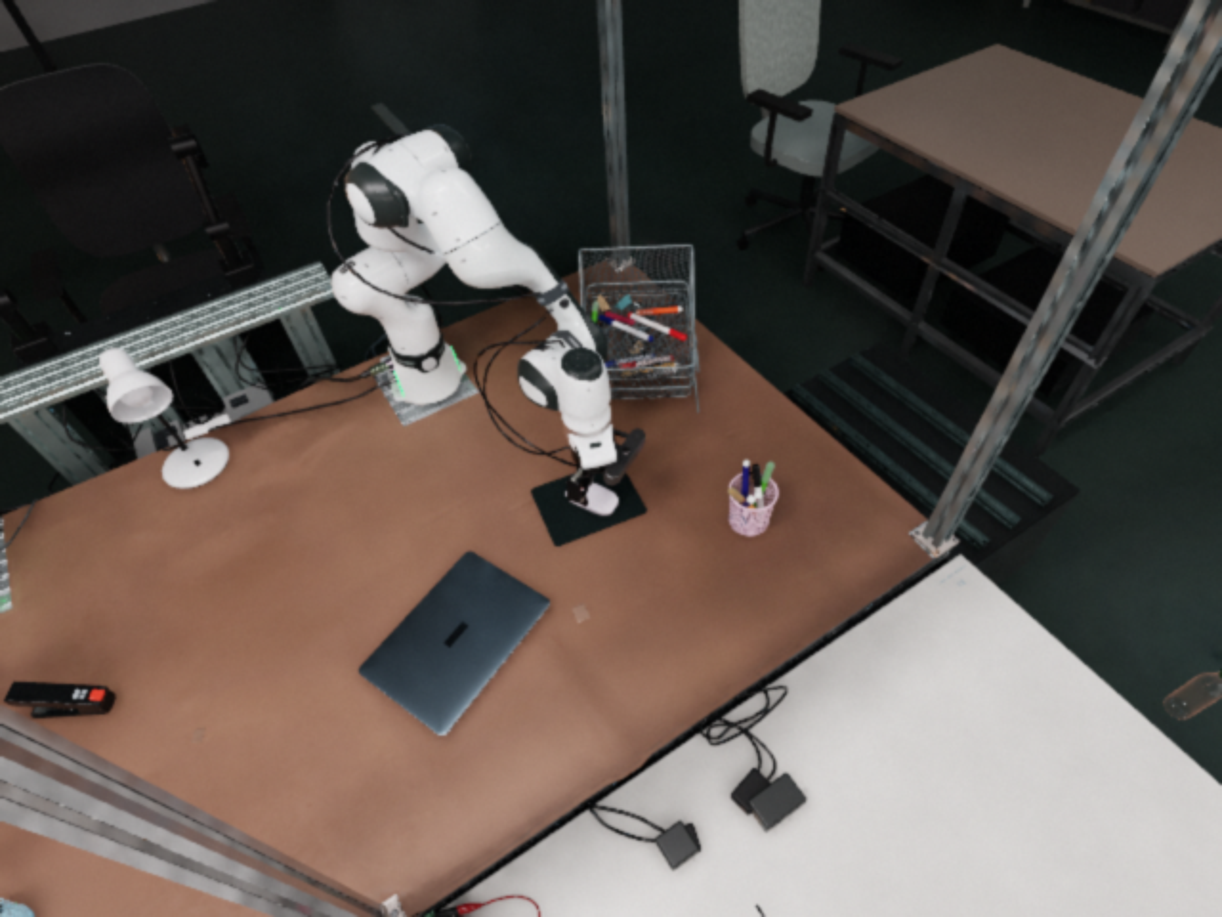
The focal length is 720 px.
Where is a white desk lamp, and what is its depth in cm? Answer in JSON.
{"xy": [199, 469], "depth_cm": 160.4}
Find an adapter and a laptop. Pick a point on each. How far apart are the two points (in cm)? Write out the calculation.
Adapter: pixel (764, 801), depth ≈ 111.1 cm
Laptop: pixel (442, 648), depth ≈ 130.4 cm
Gap in the image plane ≈ 57.5 cm
Depth gap = 130.4 - 111.1 = 19.3 cm
Straight-line distance = √(gap in the image plane² + depth gap²) = √(57.5² + 19.3²) = 60.7 cm
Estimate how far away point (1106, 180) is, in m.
0.837
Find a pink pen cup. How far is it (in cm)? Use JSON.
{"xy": [755, 524], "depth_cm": 140.8}
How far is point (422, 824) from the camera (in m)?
1.134
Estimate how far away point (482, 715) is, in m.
1.240
